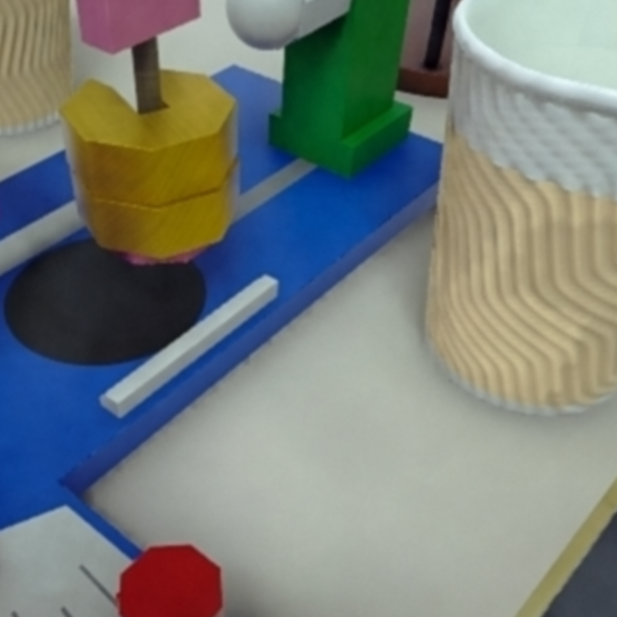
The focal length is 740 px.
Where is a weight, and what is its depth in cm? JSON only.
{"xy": [147, 167], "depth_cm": 15.2}
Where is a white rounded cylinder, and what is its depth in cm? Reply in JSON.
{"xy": [265, 18], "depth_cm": 18.5}
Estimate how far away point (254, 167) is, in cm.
24.4
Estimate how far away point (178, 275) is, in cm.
20.5
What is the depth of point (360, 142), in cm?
23.1
